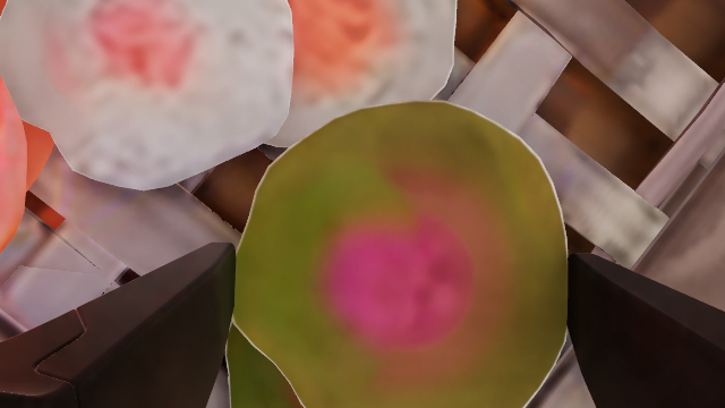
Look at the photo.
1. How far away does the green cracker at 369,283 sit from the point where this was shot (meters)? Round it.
0.10 meters
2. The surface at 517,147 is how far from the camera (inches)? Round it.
4 inches
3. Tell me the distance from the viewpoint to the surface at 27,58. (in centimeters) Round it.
14 centimeters
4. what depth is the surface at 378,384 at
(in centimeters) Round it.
11 centimeters
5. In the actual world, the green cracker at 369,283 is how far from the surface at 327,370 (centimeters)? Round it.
2 centimeters
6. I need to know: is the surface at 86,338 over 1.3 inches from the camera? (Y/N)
Y
